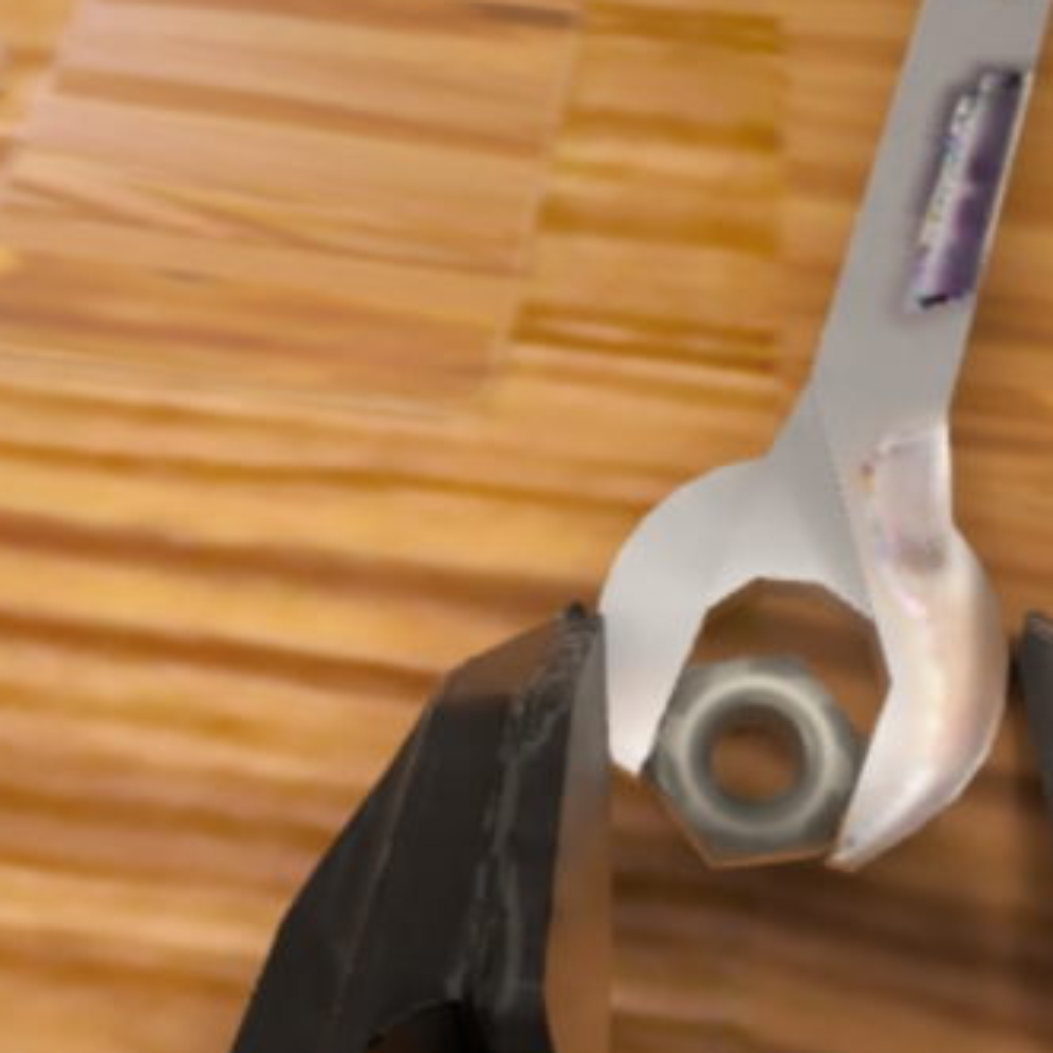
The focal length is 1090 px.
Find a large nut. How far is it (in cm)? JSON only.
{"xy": [750, 829], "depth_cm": 9.6}
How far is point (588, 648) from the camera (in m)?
0.091
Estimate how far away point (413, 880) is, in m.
0.063
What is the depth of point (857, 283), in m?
0.123
